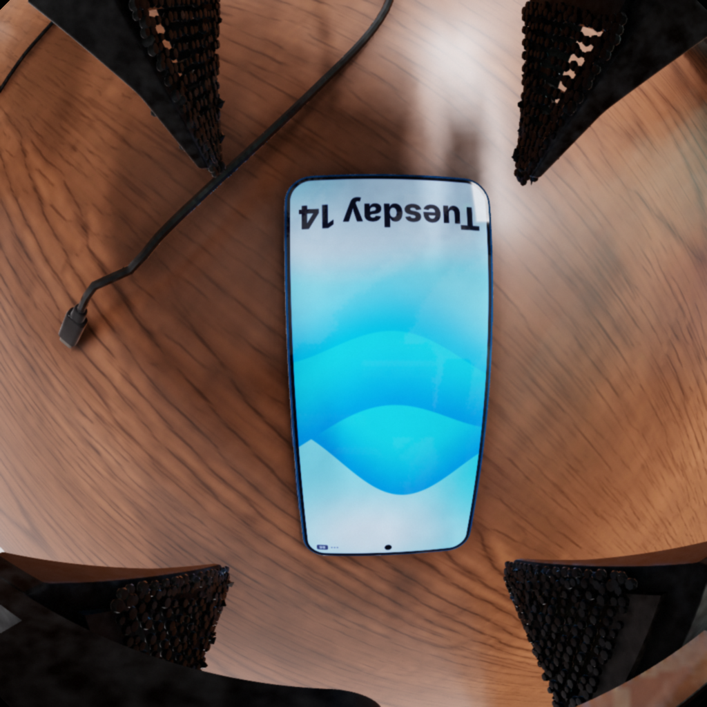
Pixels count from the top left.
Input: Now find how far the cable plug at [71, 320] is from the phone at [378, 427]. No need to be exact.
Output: Approximately 5 in.
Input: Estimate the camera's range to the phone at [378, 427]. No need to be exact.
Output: Approximately 5 in.
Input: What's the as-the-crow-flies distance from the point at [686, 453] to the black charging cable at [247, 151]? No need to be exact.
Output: Approximately 11 in.
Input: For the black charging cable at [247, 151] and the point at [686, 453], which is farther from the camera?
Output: The point at [686, 453].
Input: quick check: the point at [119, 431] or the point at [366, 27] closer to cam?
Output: The point at [366, 27].
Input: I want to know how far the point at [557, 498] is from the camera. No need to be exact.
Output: Approximately 6 in.
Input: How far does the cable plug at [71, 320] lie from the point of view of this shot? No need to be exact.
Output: Approximately 4 in.
